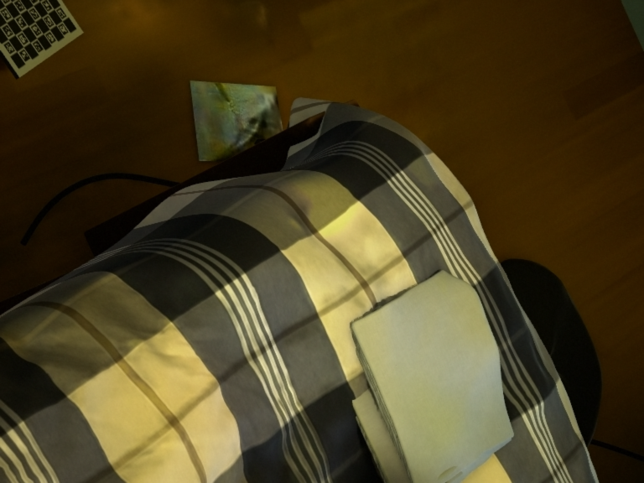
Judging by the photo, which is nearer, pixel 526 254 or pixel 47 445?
pixel 47 445

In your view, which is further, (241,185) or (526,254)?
(526,254)

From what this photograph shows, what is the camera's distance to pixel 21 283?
2333mm

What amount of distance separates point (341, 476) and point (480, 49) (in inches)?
57.27

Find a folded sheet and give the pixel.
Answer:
(451, 423)

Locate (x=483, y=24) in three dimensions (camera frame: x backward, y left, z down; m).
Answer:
(-3.093, -0.283, -0.380)

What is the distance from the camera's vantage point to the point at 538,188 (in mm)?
3068

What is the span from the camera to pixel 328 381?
175.8cm

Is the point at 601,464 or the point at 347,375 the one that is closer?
the point at 347,375

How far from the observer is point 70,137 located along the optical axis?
2450mm

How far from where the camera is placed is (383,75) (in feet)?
9.492

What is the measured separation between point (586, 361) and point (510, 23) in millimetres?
622

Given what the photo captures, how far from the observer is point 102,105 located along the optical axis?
250.2cm

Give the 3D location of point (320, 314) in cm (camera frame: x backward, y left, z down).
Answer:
(-175.6, 0.1, 7.3)

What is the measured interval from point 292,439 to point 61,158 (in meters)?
0.839

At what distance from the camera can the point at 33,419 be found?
1503 mm

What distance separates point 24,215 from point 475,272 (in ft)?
2.357

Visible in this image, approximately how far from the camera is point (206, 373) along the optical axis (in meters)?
1.642
